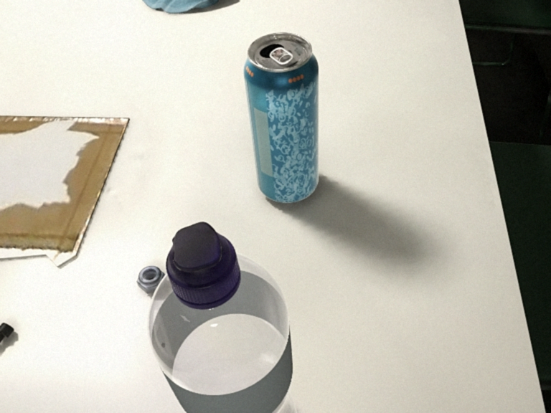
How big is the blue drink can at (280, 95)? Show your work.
Real size ≈ 16.5 cm
Endpoints: (280, 32), (280, 202)
Apparent size = 202 − 32 = 170 px
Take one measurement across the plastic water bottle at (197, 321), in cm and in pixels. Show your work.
Real size ≈ 6.8 cm
Endpoints: (147, 325), (288, 314)
Apparent size = √((288 − 147)² + (325 − 314)²) = 141 px
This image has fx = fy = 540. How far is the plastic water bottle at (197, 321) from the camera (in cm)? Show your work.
Depth = focal length × real size / apparent size = 540 × 6.8 / 141 = 26.0 cm
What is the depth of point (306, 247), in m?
0.523
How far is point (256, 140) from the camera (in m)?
0.501
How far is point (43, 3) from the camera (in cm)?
86.2
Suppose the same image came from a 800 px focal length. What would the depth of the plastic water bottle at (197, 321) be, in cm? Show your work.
Depth = focal length × real size / apparent size = 800 × 6.8 / 141 = 38.6 cm
